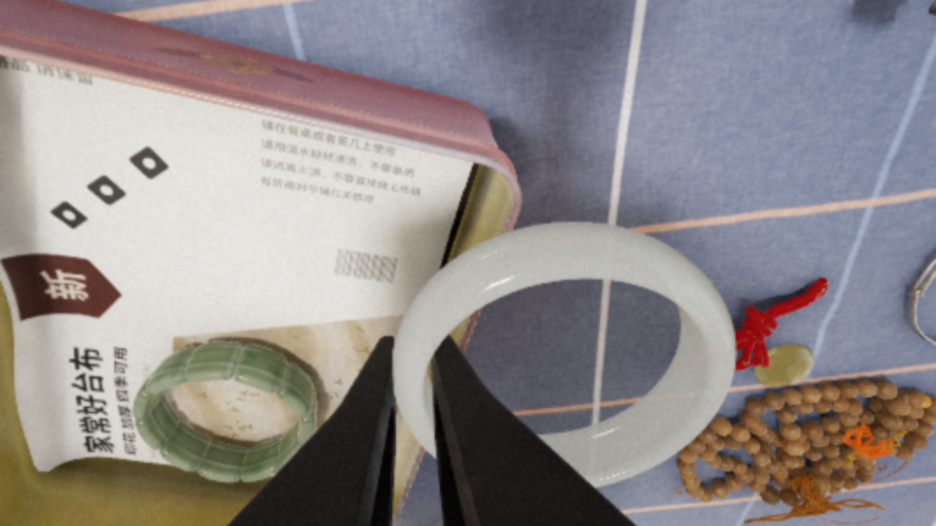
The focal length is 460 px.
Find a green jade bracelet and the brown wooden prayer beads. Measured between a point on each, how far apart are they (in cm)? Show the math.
Green jade bracelet: pixel (289, 377), depth: about 17.8 cm
Brown wooden prayer beads: pixel (922, 409), depth: about 20.8 cm
Difference across the image: about 28.0 cm
Depth difference = 20.8 - 17.8 = 3.0 cm
Distance = sqrt(difference across the image^2 + depth difference^2) = sqrt(28.0^2 + 3.0^2) = 28.2 cm
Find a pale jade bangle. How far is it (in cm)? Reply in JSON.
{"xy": [423, 324], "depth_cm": 9.2}
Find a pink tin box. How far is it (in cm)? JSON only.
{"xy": [65, 516], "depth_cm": 19.1}
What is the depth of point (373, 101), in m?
0.119
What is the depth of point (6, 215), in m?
0.148
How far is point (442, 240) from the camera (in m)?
0.163
